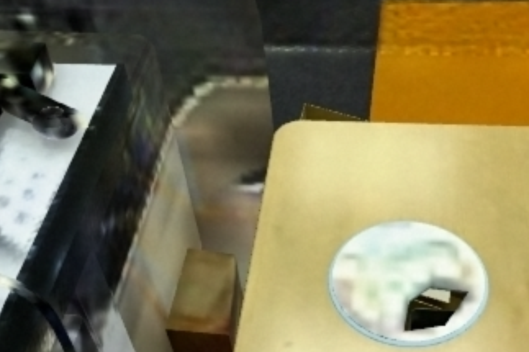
Question: I'm about to grab the oval disc. How wide is it?
Answer: 3.5 in.

Question: Depth reading at the oval disc?
Answer: 16.9 in.

